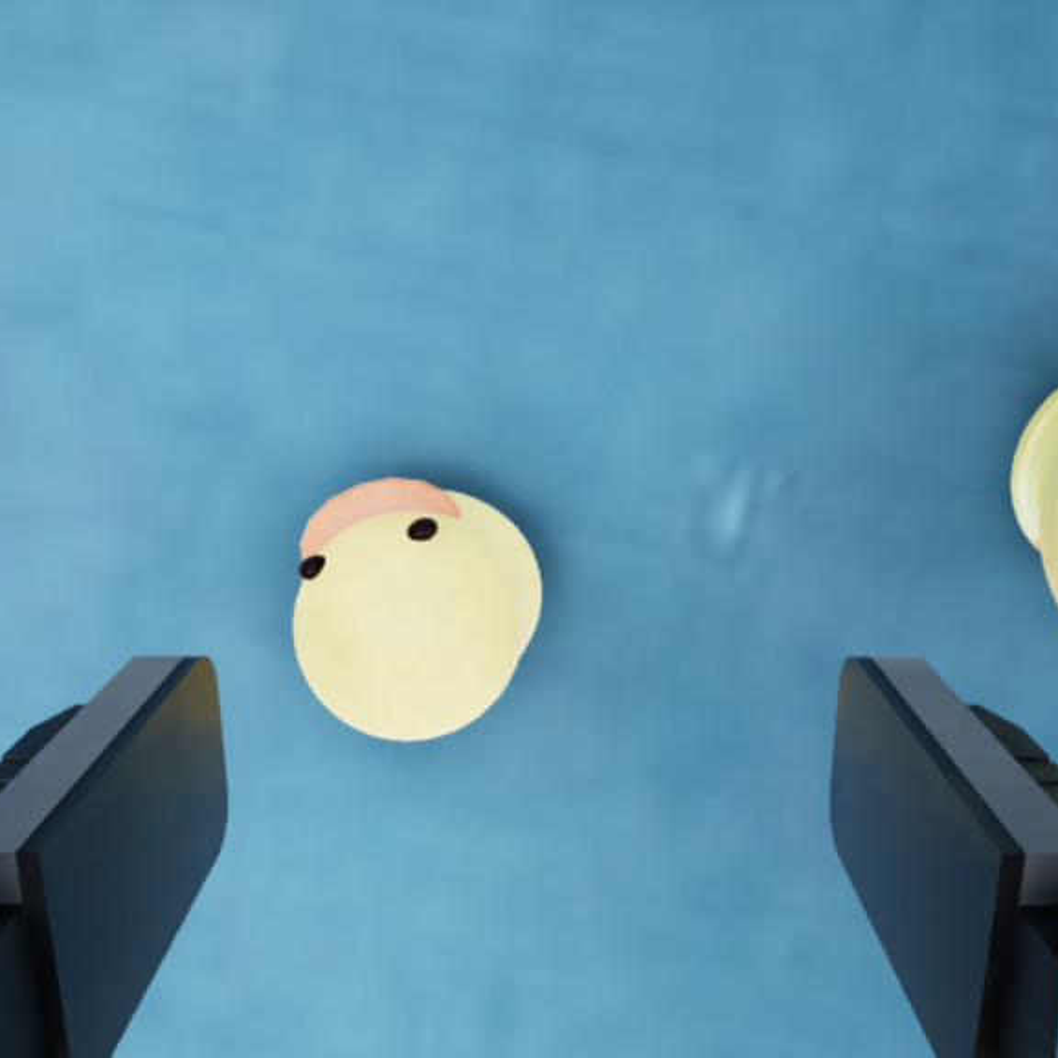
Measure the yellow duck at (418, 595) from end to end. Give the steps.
Real span ≈ 3.3 cm
Edge pixels: (406, 740), (428, 483)
Span in pixels = √((428 − 406)² + (740 − 483)²) = 258 px
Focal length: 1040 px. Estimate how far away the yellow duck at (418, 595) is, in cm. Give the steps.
Depth = focal length × real span / span in pixels = 1040 × 3.3 / 258 = 13.3 cm
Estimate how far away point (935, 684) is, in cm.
9.6
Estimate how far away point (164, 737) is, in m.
0.092
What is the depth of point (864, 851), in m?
0.099
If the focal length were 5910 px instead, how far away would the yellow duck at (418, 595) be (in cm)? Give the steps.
Depth = focal length × real span / span in pixels = 5910 × 3.3 / 258 = 75.6 cm
